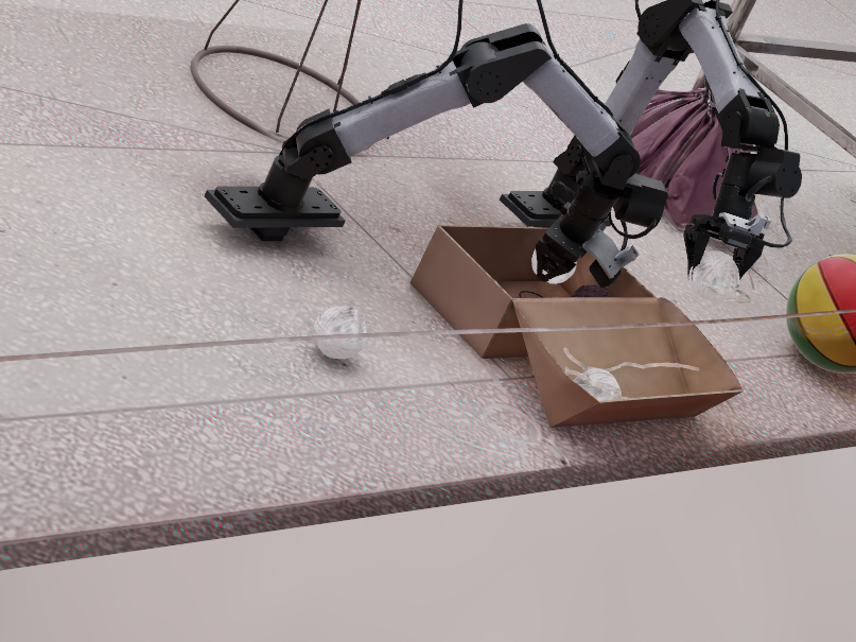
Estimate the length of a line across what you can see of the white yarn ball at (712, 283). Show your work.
Real size ~ 7.3 cm
Opposite edges: (694, 292), (739, 272)
Size in pixels = sqrt((739 - 694)**2 + (292 - 272)**2) = 49 px
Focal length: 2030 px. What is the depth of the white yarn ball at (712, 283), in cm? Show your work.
Distance = focal length * real size / size in pixels = 2030 * 7.3 / 49 = 302.4 cm
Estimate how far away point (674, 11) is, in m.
3.199
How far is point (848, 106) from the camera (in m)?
4.902
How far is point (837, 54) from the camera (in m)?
4.128
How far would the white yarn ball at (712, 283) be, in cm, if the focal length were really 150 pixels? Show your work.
Distance = focal length * real size / size in pixels = 150 * 7.3 / 49 = 22.3 cm
